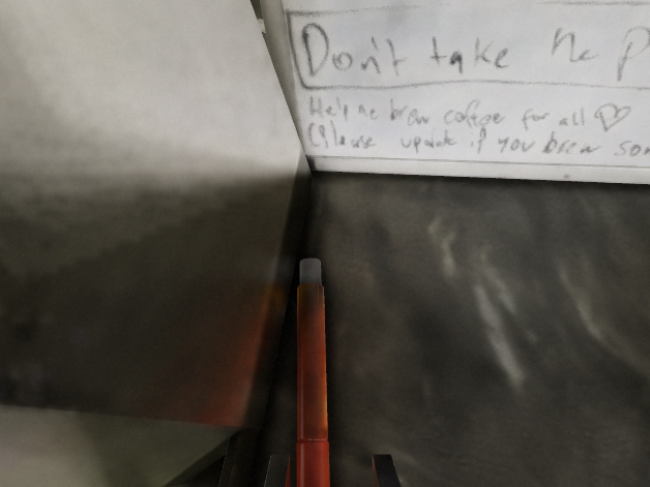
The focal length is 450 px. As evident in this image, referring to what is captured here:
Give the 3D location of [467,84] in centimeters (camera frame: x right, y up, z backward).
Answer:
(8.5, 9.5, -27.2)

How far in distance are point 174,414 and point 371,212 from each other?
0.199 m

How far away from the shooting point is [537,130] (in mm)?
285

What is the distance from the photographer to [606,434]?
246 mm

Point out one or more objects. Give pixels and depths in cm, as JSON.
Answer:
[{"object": "red pen", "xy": [306, 373], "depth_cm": 26.6}]

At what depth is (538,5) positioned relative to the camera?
0.773ft

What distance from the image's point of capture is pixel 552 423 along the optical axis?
25.2 cm

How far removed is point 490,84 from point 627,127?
0.283 ft

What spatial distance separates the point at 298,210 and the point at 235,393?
0.417 feet

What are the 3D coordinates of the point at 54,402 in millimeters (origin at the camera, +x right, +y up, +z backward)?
(-65, -38, -108)

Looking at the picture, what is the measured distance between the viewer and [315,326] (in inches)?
10.92

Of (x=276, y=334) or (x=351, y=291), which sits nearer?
(x=276, y=334)

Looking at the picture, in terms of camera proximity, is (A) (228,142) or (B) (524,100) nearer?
(A) (228,142)

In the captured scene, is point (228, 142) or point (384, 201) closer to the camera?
point (228, 142)

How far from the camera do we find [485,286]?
0.946 ft

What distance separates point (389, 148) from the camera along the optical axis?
31.5 cm

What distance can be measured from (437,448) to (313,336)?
0.093 metres

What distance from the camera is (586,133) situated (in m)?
0.280
